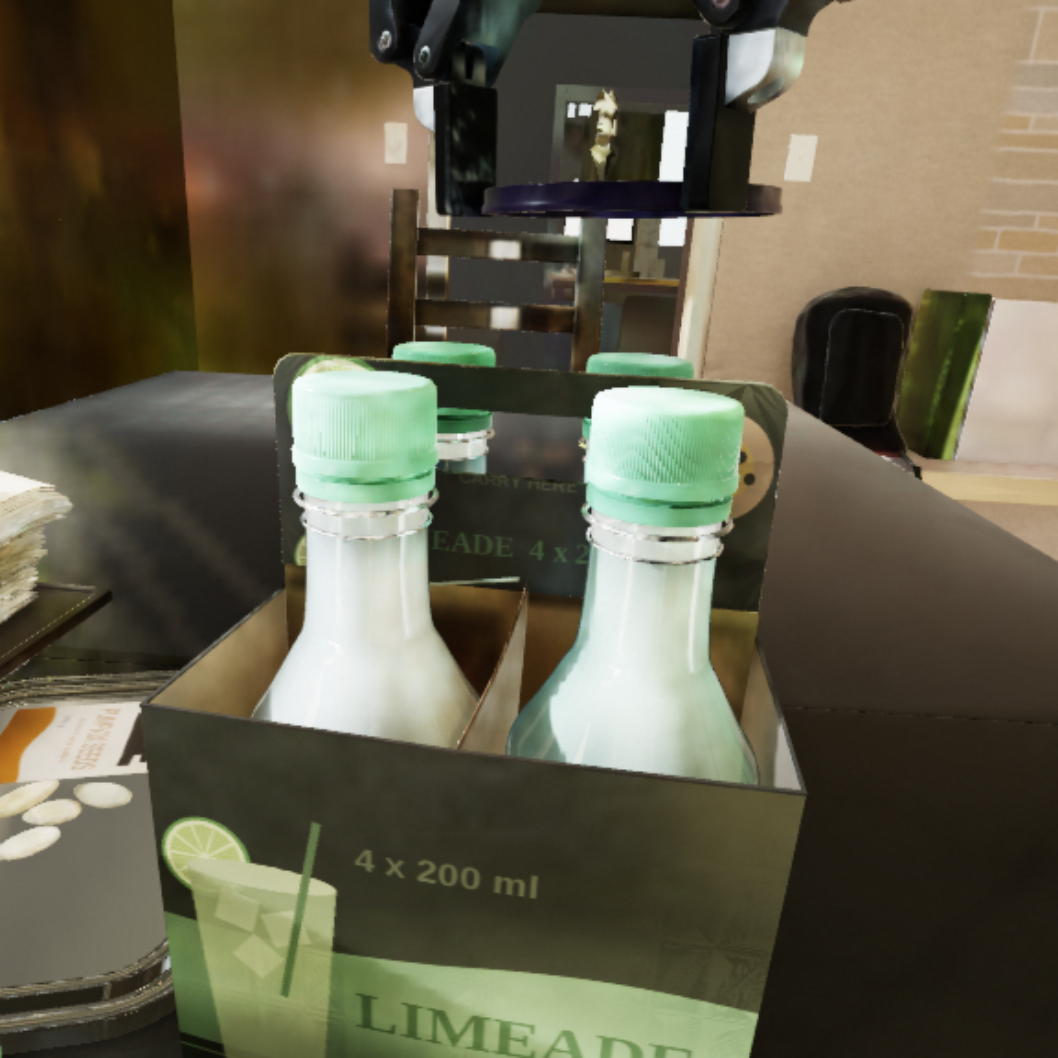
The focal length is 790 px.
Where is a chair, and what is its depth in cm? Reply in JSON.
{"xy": [463, 245], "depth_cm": 148.9}
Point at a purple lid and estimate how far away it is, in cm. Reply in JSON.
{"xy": [546, 204], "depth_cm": 21.2}
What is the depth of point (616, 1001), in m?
0.139
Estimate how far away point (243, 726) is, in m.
0.134
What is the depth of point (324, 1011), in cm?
15.2
